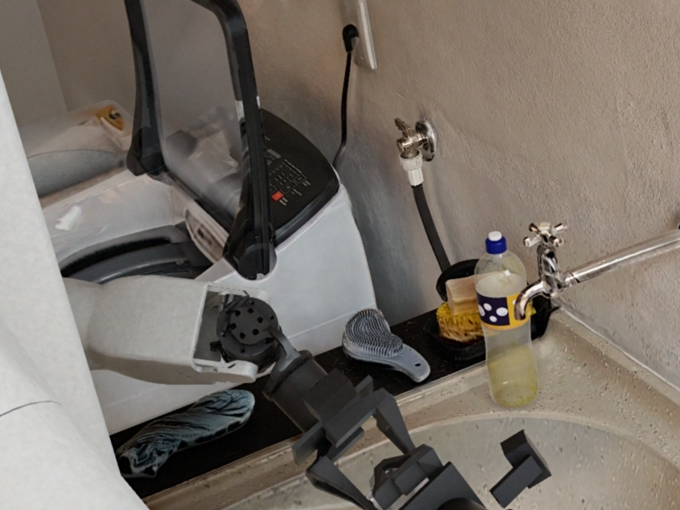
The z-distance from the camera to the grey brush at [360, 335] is 1.73 metres.
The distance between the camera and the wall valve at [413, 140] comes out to 1.88 metres.
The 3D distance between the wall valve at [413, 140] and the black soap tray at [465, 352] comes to 0.35 metres.
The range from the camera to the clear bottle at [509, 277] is 1.52 metres.
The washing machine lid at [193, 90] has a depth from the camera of 2.10 metres.
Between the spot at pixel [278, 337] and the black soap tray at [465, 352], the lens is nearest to the spot at pixel [278, 337].
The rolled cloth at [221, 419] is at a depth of 1.61 metres.
